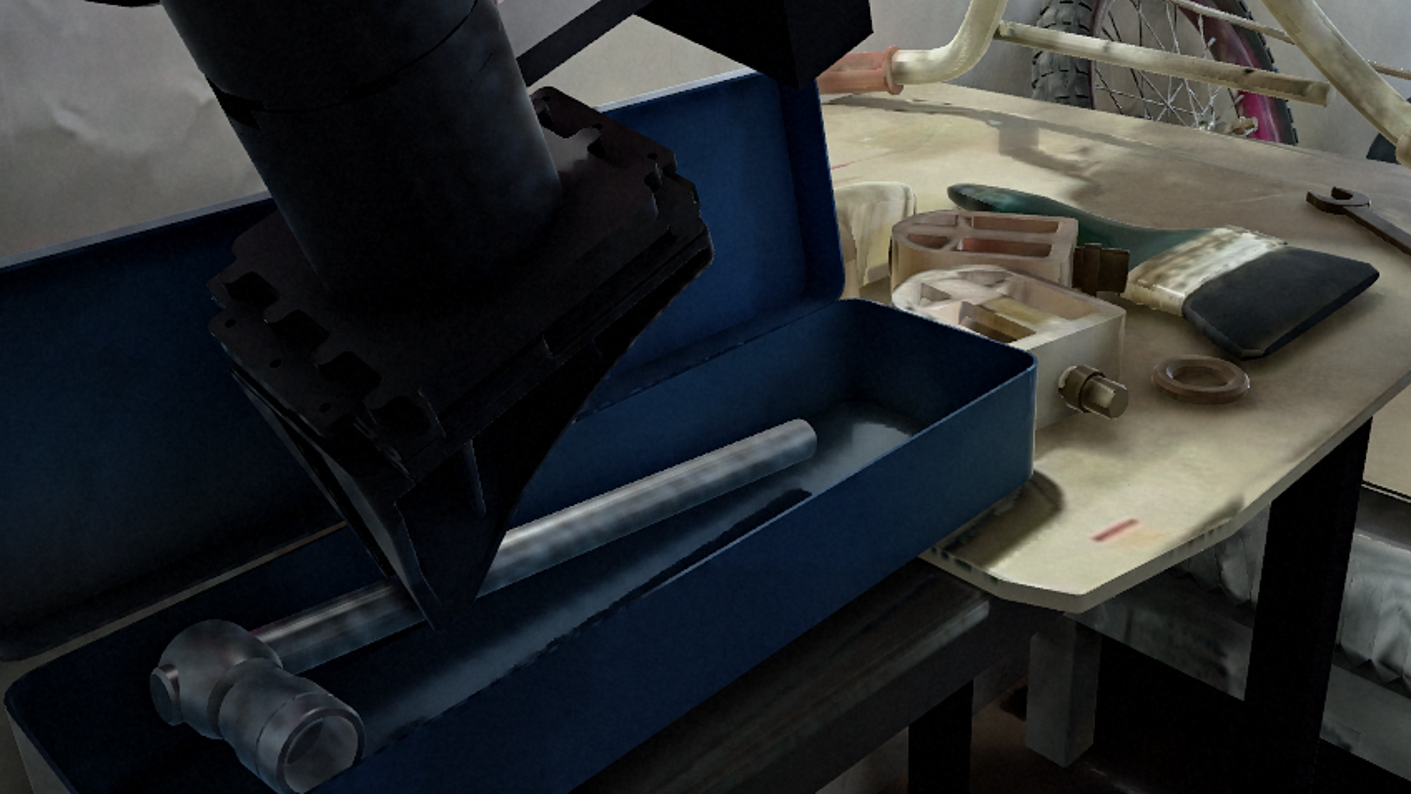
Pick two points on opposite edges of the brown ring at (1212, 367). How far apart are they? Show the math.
Physical size ≈ 3.6 cm
Opposite edges: (1151, 379), (1247, 379)
Size in the image = 1247 - 1151 = 96 px
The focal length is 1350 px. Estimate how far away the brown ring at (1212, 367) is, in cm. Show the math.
Depth = focal length * physical size / size in the image = 1350 * 3.6 / 96 = 50.6 cm
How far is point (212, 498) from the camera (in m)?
0.363
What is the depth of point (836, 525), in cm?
38.3
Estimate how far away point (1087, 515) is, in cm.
44.2
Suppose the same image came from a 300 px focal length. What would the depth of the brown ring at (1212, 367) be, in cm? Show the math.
Depth = focal length * physical size / size in the image = 300 * 3.6 / 96 = 11.2 cm
